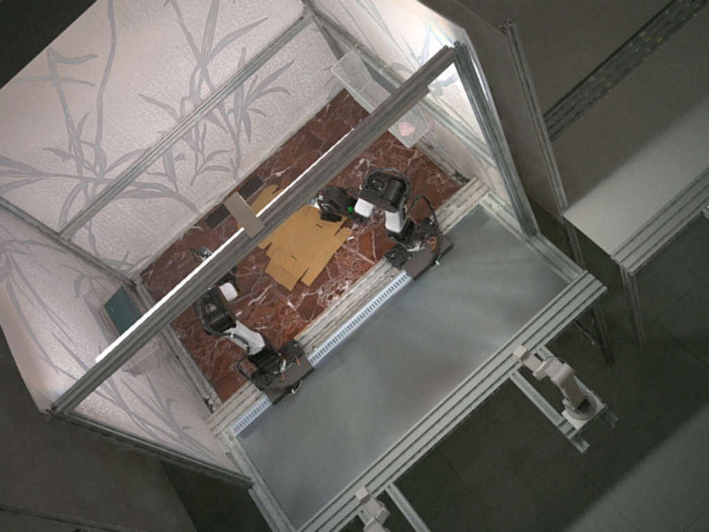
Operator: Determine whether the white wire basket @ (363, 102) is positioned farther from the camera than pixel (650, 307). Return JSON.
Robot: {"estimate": false}
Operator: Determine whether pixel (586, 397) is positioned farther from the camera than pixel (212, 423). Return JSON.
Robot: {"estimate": false}
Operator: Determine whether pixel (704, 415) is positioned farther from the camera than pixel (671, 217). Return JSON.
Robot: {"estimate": true}
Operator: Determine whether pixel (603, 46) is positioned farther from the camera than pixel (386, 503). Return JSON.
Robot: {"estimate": false}
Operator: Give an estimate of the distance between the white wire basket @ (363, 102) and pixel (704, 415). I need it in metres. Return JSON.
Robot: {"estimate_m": 1.64}
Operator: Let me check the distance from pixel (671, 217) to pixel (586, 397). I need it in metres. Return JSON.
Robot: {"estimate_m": 0.66}
